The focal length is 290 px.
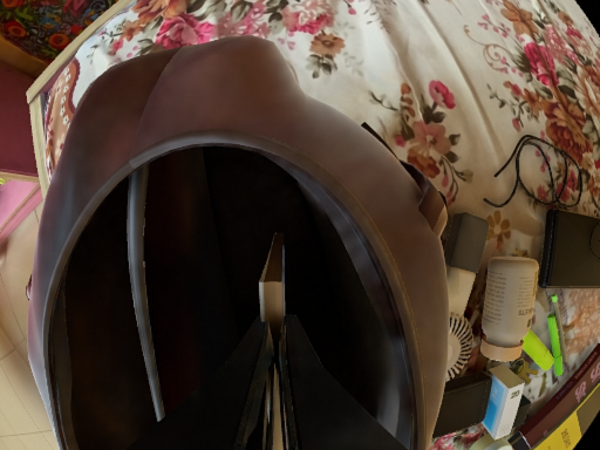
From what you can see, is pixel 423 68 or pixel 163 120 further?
pixel 423 68

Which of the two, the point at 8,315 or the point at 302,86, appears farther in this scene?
the point at 8,315

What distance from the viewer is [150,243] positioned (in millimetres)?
90

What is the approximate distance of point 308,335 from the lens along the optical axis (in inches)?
10.26

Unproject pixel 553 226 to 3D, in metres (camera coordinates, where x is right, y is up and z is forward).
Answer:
(0.287, -0.002, 0.246)

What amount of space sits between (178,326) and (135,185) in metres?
0.068

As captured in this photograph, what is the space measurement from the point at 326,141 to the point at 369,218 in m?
0.025

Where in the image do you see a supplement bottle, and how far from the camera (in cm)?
(505, 329), 22.3 cm

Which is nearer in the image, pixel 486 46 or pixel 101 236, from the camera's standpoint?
pixel 101 236

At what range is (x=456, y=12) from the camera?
0.880ft

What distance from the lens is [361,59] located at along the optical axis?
0.271 m

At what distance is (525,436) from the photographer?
251mm

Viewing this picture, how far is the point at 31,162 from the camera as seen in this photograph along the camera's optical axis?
21.82 inches

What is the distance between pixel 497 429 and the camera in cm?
23.0

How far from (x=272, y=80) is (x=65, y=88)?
372 millimetres

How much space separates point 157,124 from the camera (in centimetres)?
6.6

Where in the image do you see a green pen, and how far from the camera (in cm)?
(557,352), 25.9 cm

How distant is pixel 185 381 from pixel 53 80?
452 mm

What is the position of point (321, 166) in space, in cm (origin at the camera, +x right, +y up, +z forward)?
(0.5, 1.3, 6.3)
